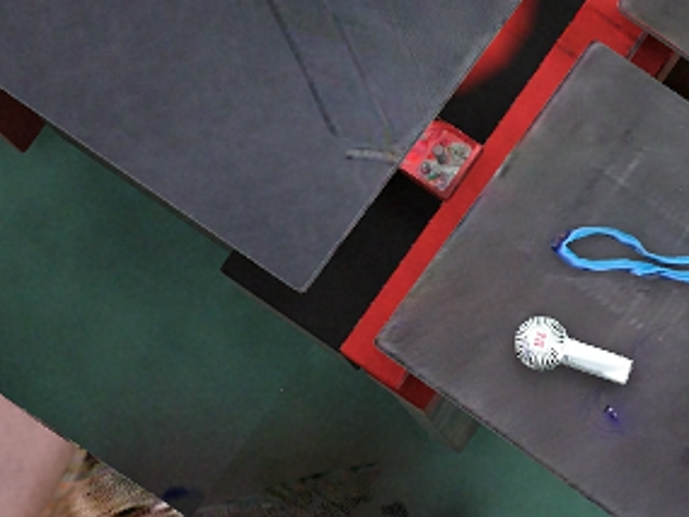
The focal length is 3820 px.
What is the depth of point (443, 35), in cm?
456.8
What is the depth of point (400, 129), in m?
4.548
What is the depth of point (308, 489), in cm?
530.8
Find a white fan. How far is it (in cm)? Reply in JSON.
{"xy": [600, 361], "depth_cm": 445.0}
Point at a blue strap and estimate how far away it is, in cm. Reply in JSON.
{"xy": [559, 245], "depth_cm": 450.1}
